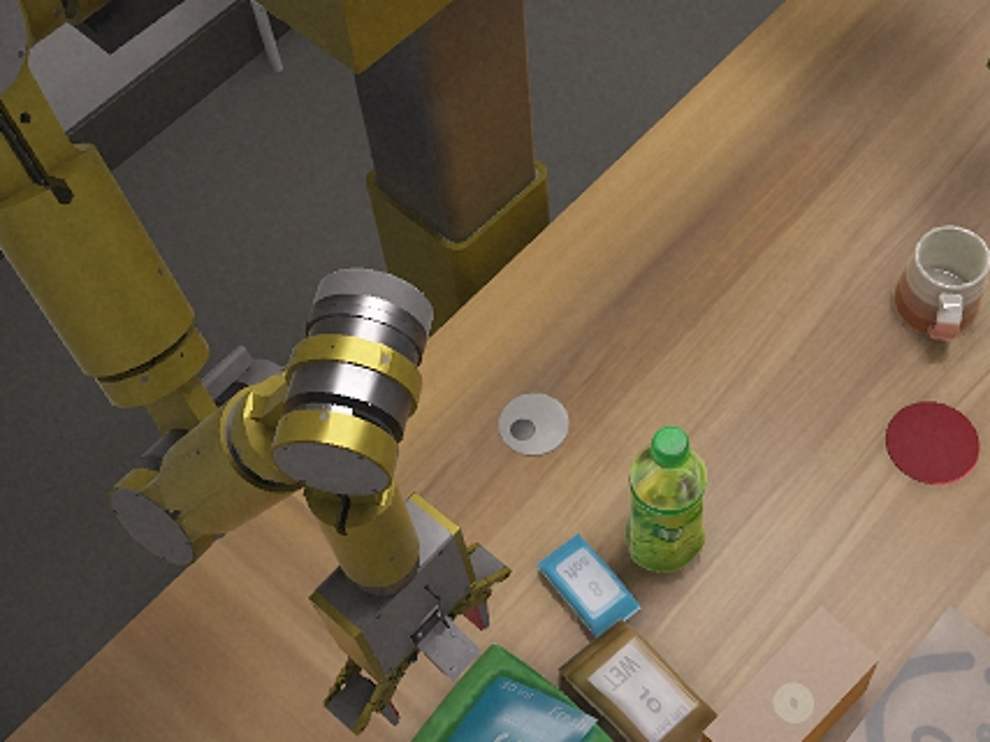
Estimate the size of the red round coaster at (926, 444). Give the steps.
True span ≈ 8.7 cm
Edges: (885, 442), (977, 442)
Span in pixels = 977 − 885 = 92 px
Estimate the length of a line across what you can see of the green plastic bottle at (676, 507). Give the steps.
True span ≈ 6.2 cm
Edges: (631, 506), (704, 509)
Span in pixels = √((704 − 631)² + (509 − 506)²) = 73 px
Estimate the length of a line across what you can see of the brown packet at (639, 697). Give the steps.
True span ≈ 6.9 cm
Edges: (612, 724), (671, 667)
Span in pixels = √((671 − 612)² + (724 − 667)²) = 82 px
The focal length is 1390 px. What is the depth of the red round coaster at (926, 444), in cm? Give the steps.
Distance = focal length × true span ÷ span in pixels = 1390 × 8.7 ÷ 92 = 131.4 cm
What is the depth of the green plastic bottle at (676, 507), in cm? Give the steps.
Distance = focal length × true span ÷ span in pixels = 1390 × 6.2 ÷ 73 = 118.1 cm
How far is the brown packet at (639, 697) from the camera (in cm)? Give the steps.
Distance = focal length × true span ÷ span in pixels = 1390 × 6.9 ÷ 82 = 117.0 cm
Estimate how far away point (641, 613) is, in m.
1.246
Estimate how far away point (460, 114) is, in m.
1.260
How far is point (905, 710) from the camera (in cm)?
120.0
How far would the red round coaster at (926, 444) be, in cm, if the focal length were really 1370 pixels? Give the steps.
Distance = focal length × true span ÷ span in pixels = 1370 × 8.7 ÷ 92 = 129.6 cm
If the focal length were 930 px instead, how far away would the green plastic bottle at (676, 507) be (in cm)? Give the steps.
Distance = focal length × true span ÷ span in pixels = 930 × 6.2 ÷ 73 = 79.0 cm
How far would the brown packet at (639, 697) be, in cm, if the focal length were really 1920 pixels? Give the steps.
Distance = focal length × true span ÷ span in pixels = 1920 × 6.9 ÷ 82 = 161.6 cm
